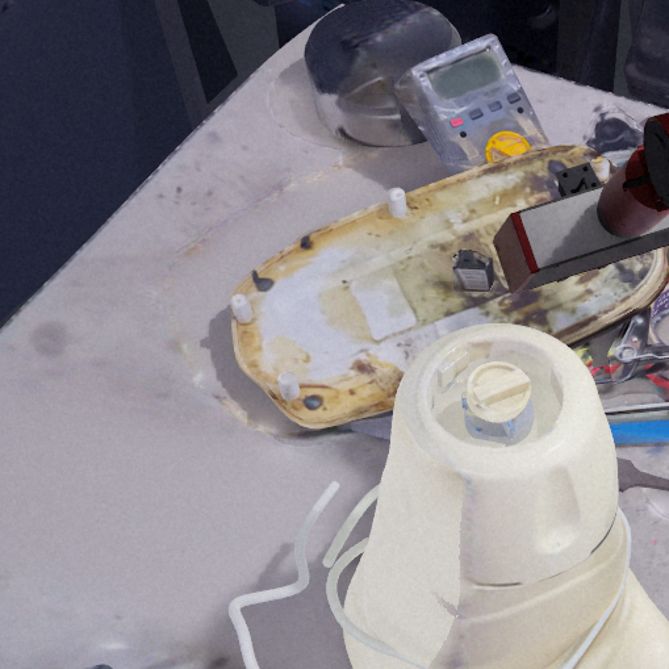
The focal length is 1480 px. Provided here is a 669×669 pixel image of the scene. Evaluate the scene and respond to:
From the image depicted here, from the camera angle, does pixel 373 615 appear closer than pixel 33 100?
Yes

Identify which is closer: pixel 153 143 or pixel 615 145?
pixel 615 145

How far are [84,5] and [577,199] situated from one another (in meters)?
1.553

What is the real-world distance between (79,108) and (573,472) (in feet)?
5.817

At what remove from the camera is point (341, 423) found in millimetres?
1183

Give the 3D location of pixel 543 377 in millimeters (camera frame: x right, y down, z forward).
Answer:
(129, 27, 915)

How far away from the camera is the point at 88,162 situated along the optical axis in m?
2.565

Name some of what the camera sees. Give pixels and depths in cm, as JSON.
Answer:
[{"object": "grey multimeter", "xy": [463, 87], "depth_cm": 132.2}]

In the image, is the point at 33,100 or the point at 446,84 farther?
the point at 33,100

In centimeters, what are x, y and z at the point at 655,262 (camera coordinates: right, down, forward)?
(26.4, -5.9, 121.4)

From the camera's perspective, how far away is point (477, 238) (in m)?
1.253

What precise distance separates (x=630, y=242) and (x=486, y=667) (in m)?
0.299

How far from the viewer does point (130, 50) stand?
2.563 metres

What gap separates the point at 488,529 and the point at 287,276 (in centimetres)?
45.2

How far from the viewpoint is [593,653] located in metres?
0.963

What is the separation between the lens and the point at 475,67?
52.32 inches

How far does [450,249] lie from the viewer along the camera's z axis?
125.6 cm

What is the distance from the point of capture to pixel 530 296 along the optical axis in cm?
121.1
